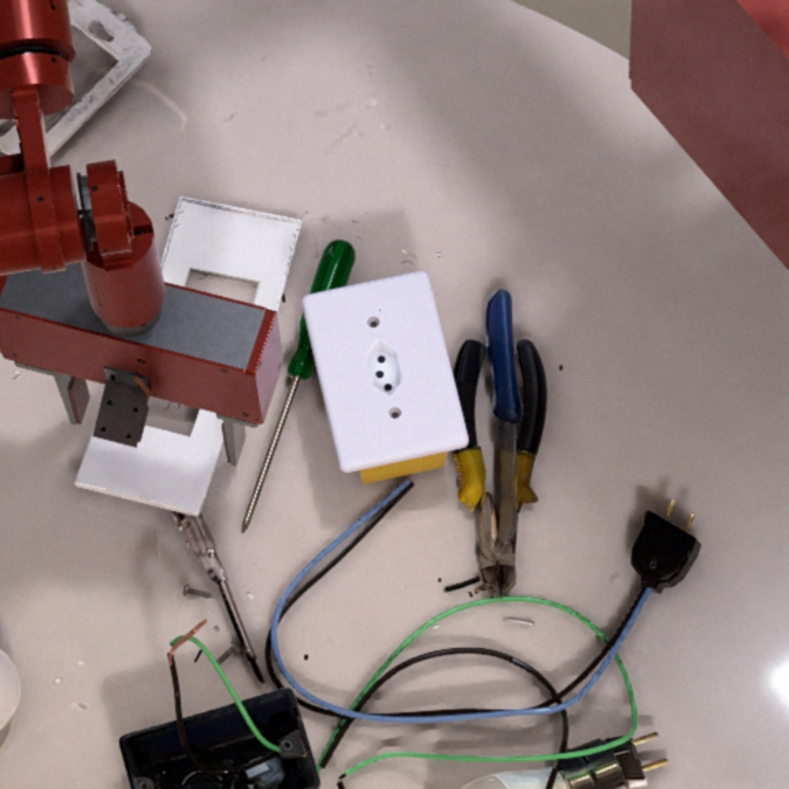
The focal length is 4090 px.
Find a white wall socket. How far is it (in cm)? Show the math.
Position in the image: (404, 392)
Opposite edges: (364, 282), (408, 473)
Apparent size = sqrt((408 - 364)**2 + (473 - 282)**2) = 196 px
Real size ~ 12.0 cm
Distance = focal length * real size / apparent size = 4090 * 12.0 / 196 = 250.4 cm
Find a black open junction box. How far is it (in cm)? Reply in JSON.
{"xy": [163, 759], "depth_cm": 244.7}
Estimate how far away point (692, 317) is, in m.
2.55
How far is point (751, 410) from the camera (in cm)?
252.2
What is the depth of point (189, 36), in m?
2.65
